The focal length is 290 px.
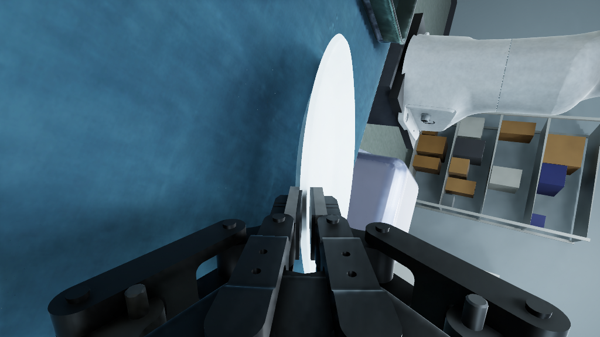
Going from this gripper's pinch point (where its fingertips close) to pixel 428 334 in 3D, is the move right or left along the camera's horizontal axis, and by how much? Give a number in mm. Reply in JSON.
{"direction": "right", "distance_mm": 25}

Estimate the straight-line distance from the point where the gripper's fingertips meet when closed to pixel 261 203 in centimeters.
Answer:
9.3

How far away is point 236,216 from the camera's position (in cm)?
21.5

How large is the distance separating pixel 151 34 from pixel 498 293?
0.17 metres

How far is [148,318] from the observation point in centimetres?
7.5

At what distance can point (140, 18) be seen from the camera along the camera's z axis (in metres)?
0.14

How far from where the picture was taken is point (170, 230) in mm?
170

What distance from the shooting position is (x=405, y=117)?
1.669 feet

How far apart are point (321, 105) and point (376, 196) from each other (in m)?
0.34

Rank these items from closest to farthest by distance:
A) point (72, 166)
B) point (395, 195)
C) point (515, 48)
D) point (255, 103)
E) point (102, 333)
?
1. point (102, 333)
2. point (72, 166)
3. point (255, 103)
4. point (515, 48)
5. point (395, 195)

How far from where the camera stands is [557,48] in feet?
1.26

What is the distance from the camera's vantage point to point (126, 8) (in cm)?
13.0

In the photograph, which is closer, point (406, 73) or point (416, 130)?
point (406, 73)

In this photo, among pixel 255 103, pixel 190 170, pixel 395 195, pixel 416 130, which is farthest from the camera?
pixel 416 130

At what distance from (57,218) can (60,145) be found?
3.2 centimetres

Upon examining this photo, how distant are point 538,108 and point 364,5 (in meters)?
0.30

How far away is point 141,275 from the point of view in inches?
3.16

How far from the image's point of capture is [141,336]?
0.234 feet

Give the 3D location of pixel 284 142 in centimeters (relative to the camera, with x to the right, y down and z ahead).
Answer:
(-1.3, -2.3, 24.9)

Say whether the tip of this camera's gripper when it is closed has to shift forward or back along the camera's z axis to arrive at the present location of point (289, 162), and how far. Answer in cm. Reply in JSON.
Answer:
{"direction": "forward", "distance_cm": 10.9}

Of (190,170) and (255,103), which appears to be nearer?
(190,170)

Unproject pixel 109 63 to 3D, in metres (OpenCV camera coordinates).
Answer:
(-0.085, -0.047, 0.129)

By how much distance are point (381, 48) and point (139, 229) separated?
374 millimetres

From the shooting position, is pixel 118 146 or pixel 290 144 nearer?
pixel 118 146

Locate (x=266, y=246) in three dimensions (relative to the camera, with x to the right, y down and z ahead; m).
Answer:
(-0.010, 0.023, 0.086)

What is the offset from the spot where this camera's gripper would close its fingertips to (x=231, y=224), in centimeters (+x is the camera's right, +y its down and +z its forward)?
(-2.9, 0.0, -4.6)

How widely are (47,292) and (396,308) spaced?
145 millimetres
